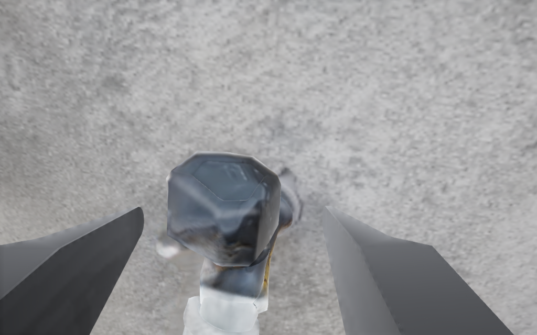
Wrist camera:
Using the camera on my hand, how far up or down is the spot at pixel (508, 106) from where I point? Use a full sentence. To bring the jaws onto the spot at pixel (508, 106) vertically in the wrist view, the gripper should travel 2.5 centimetres up.
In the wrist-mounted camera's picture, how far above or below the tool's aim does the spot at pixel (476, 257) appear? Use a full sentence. To line the gripper up with the spot at pixel (476, 257) in its own frame, it must move 4.1 centimetres down.
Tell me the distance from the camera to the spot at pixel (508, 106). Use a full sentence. The spot at pixel (508, 106) appears at a camera distance of 11.6 centimetres.
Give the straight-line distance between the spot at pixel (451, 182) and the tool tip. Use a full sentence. Right now, the spot at pixel (451, 182) is 9.3 centimetres from the gripper tips.
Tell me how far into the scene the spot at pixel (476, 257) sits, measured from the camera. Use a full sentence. The spot at pixel (476, 257) lies at roughly 14.5 centimetres from the camera.
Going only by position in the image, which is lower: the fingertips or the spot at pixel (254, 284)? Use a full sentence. The spot at pixel (254, 284) is lower in the image.
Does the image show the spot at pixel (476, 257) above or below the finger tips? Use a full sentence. The spot at pixel (476, 257) appears below the finger tips in the image.
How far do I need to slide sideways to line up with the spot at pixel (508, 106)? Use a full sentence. The lateral shift required before the jaws line up with the spot at pixel (508, 106) is 9.4 centimetres to the right.
